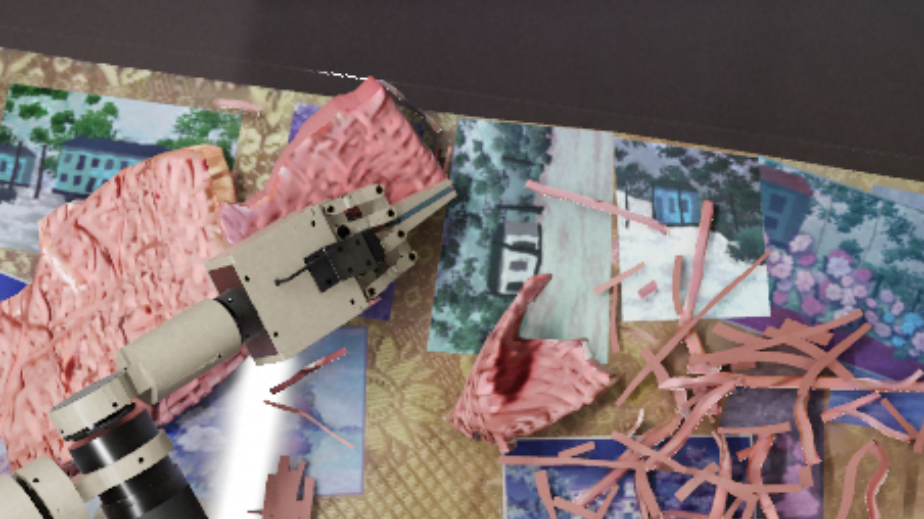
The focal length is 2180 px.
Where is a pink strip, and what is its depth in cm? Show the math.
Location: (687, 307)
Edge pixels: (684, 326), (711, 202)
Apparent size = sqrt((711 - 684)^2 + (326 - 202)^2) = 127 px
True size: about 9.6 cm
Distance from the camera = focal length * true size / apparent size = 2180 * 9.6 / 127 = 164.8 cm
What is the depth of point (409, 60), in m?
2.490
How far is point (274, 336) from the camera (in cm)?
147.9
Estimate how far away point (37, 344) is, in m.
1.598
